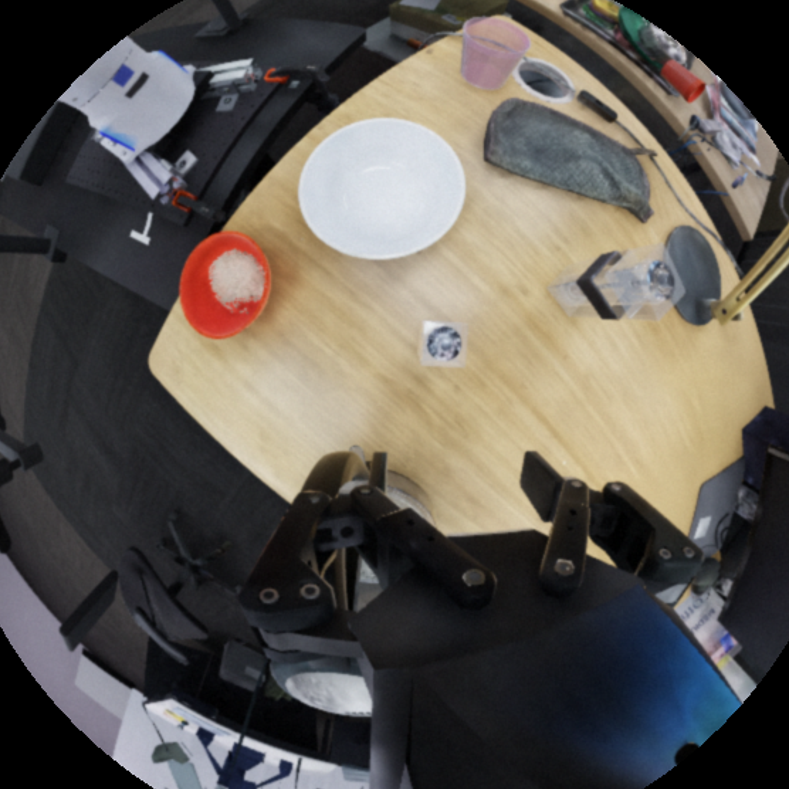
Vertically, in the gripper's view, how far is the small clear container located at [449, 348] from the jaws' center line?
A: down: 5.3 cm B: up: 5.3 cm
B
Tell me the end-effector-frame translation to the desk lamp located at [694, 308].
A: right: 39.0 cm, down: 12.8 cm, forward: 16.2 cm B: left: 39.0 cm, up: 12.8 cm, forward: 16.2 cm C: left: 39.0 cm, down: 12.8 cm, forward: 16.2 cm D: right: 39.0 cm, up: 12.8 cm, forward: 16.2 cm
D
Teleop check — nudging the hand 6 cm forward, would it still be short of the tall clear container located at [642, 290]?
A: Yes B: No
B
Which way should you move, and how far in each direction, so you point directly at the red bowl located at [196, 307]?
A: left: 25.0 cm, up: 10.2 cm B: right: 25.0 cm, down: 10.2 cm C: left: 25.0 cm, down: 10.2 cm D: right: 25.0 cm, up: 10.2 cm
A
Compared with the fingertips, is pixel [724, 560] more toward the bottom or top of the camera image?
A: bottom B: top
A
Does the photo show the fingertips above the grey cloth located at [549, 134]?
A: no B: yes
A
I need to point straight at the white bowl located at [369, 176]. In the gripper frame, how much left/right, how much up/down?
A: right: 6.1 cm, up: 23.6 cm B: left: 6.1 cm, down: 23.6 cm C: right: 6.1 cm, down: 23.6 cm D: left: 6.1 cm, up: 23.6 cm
D
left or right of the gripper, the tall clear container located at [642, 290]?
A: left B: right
B
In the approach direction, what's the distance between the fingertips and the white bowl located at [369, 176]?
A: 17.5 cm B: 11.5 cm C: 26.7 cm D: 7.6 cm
A
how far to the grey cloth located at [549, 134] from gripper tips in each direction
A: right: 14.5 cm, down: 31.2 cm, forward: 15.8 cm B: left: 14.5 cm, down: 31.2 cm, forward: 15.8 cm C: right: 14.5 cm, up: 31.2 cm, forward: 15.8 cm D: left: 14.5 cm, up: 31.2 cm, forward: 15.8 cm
C
